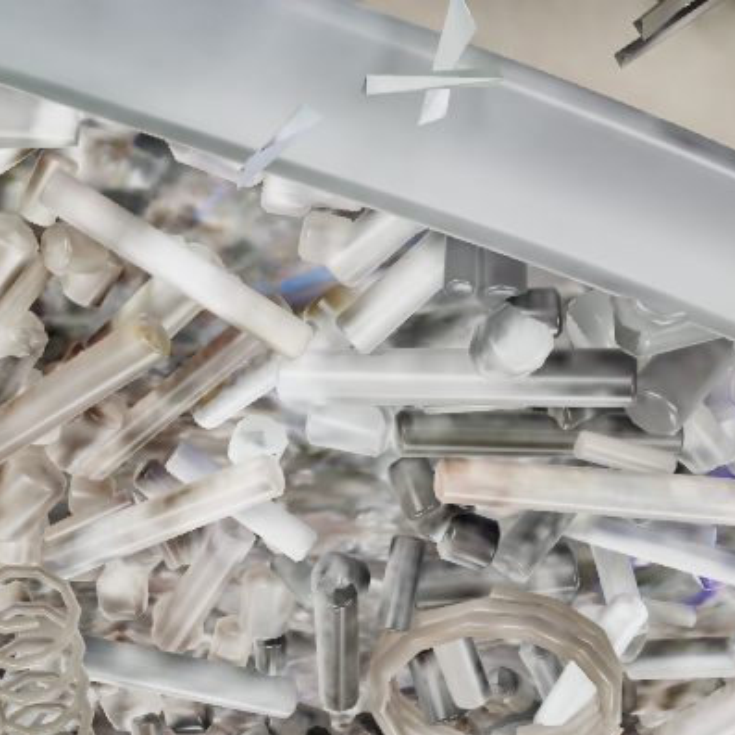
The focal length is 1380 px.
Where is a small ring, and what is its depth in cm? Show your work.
Position in the image: (515, 615)
Endpoints: (368, 687), (621, 687)
Size in pixels = 621 - 368 = 253 px
Physical size ~ 2.5 cm
Distance from the camera = focal length * physical size / size in pixels = 1380 * 2.5 / 253 = 13.6 cm
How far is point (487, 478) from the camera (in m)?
0.122
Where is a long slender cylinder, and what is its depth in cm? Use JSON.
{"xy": [506, 487], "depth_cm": 12.2}
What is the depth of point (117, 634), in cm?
14.7
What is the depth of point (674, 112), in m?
0.133
